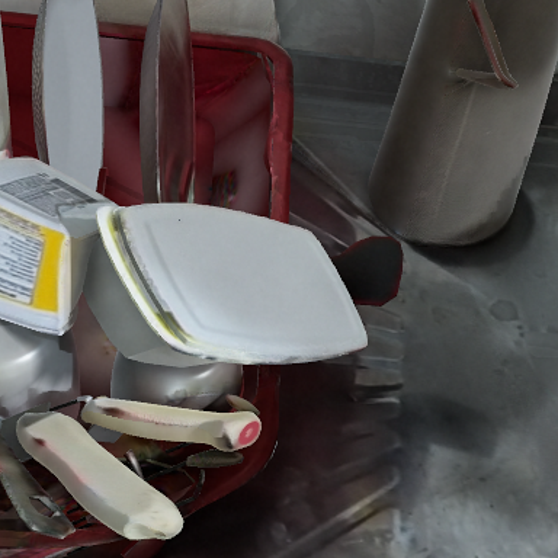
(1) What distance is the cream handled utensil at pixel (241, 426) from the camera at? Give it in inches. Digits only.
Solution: 32.2
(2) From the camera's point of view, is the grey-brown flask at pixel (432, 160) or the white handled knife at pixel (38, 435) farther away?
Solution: grey-brown flask
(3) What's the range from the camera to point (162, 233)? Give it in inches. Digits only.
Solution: 33.7
